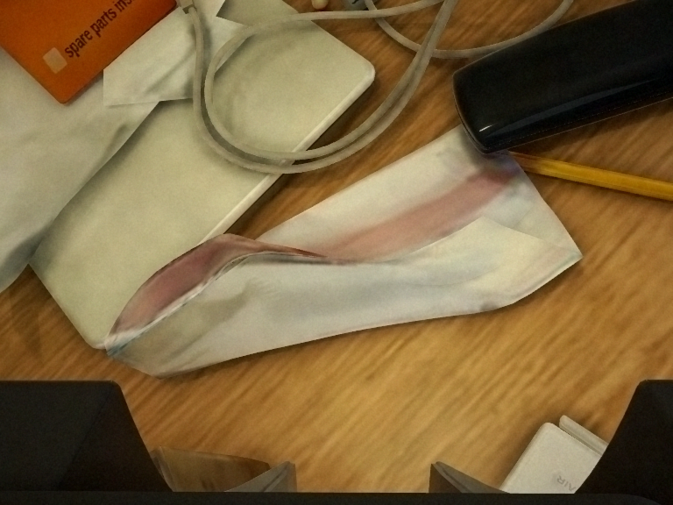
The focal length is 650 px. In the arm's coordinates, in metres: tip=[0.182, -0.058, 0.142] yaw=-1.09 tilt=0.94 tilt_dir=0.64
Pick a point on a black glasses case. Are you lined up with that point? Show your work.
Black glasses case: at (592, 68)
Where the gripper would land if lowered straight down: (428, 492)
Offset right in the image ≈ 0.091 m
Offset up in the image ≈ 0.189 m
Image right, in the arm's axes = (cos(yaw), sin(yaw)) = (cos(-1.09), sin(-1.09)) = (0.462, -0.887)
Image up, in the arm's axes = (-sin(yaw), cos(yaw)) = (0.887, 0.462)
Move = offset right * image right + offset up * image up = 0.091 * (0.462, -0.887) + 0.189 * (0.887, 0.462) = (0.210, 0.007) m
Goal = tip + move = (0.182, -0.058) + (0.210, 0.007) = (0.392, -0.051) m
Length of the move = sqrt(0.210^2 + 0.007^2) = 0.210 m
Lined up (within 0.02 m)? 0.210 >= 0.02, so no
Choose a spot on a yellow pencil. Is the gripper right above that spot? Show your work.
Yellow pencil: at (619, 179)
Where the gripper would land if lowered straight down: (428, 492)
Offset right in the image ≈ 0.099 m
Offset up in the image ≈ 0.140 m
Image right, in the arm's axes = (cos(yaw), sin(yaw)) = (cos(-1.09), sin(-1.09)) = (0.462, -0.887)
Image up, in the arm's axes = (-sin(yaw), cos(yaw)) = (0.887, 0.462)
Move = offset right * image right + offset up * image up = 0.099 * (0.462, -0.887) + 0.140 * (0.887, 0.462) = (0.170, -0.023) m
Goal = tip + move = (0.182, -0.058) + (0.170, -0.023) = (0.352, -0.081) m
Length of the move = sqrt(0.170^2 + (-0.023)^2) = 0.172 m
Lined up (within 0.02 m)? 0.172 >= 0.02, so no
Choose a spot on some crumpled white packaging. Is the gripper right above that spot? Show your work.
Crumpled white packaging: at (440, 232)
Where the gripper would land if lowered straight down: (428, 492)
Offset right in the image ≈ 0.012 m
Offset up in the image ≈ 0.123 m
Image right, in the arm's axes = (cos(yaw), sin(yaw)) = (cos(-1.09), sin(-1.09)) = (0.462, -0.887)
Image up, in the arm's axes = (-sin(yaw), cos(yaw)) = (0.887, 0.462)
Move = offset right * image right + offset up * image up = 0.012 * (0.462, -0.887) + 0.123 * (0.887, 0.462) = (0.115, 0.046) m
Goal = tip + move = (0.182, -0.058) + (0.115, 0.046) = (0.297, -0.012) m
Length of the move = sqrt(0.115^2 + 0.046^2) = 0.124 m
Lined up (within 0.02 m)? 0.124 >= 0.02, so no
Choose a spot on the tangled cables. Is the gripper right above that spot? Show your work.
Tangled cables: at (428, 44)
Where the gripper would land if lowered straight down: (428, 492)
Offset right in the image ≈ 0.014 m
Offset up in the image ≈ 0.216 m
Image right, in the arm's axes = (cos(yaw), sin(yaw)) = (cos(-1.09), sin(-1.09)) = (0.462, -0.887)
Image up, in the arm's axes = (-sin(yaw), cos(yaw)) = (0.887, 0.462)
Move = offset right * image right + offset up * image up = 0.014 * (0.462, -0.887) + 0.216 * (0.887, 0.462) = (0.198, 0.087) m
Goal = tip + move = (0.182, -0.058) + (0.198, 0.087) = (0.380, 0.029) m
Length of the move = sqrt(0.198^2 + 0.087^2) = 0.216 m
Lined up (within 0.02 m)? 0.216 >= 0.02, so no
